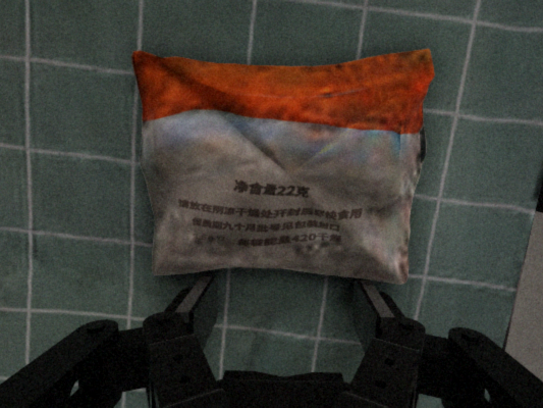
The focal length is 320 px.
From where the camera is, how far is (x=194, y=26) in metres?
0.141

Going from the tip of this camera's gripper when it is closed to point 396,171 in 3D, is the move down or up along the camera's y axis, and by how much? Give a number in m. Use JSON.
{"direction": "up", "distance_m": 0.057}

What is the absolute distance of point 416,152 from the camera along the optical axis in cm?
13.2

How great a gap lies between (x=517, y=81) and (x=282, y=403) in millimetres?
157

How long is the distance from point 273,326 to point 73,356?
0.091 meters

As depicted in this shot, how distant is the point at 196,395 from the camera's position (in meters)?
0.068

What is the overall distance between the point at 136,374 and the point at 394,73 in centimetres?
13.9

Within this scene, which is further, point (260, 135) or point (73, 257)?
point (73, 257)

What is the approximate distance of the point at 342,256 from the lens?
0.137m

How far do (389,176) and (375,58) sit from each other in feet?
0.159

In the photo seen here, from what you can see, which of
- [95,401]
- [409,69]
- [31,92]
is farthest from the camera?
[31,92]

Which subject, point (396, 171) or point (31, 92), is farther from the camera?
point (31, 92)

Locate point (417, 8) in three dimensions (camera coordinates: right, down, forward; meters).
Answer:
(0.062, -0.083, 0.134)

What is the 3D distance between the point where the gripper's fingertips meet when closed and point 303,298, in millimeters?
11

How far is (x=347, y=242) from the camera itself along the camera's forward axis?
133 millimetres

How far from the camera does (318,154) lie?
124 mm

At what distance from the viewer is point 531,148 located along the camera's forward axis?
0.451 feet

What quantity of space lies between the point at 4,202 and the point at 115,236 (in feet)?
0.170

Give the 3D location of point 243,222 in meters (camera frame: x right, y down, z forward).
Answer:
(-0.011, 0.008, 0.130)

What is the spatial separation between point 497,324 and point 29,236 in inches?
8.99

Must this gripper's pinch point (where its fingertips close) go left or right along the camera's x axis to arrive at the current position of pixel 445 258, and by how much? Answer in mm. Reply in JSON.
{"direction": "right", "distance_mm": 77}

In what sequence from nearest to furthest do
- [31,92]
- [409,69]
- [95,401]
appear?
[95,401], [409,69], [31,92]

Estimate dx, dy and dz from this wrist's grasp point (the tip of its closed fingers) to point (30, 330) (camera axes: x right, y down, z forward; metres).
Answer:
(-0.124, 0.017, 0.014)

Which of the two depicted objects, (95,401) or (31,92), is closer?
(95,401)

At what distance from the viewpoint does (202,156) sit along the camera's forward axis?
13.0cm

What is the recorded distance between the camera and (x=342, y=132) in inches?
4.77

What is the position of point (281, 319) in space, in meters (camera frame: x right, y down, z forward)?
(0.005, 0.057, 0.160)
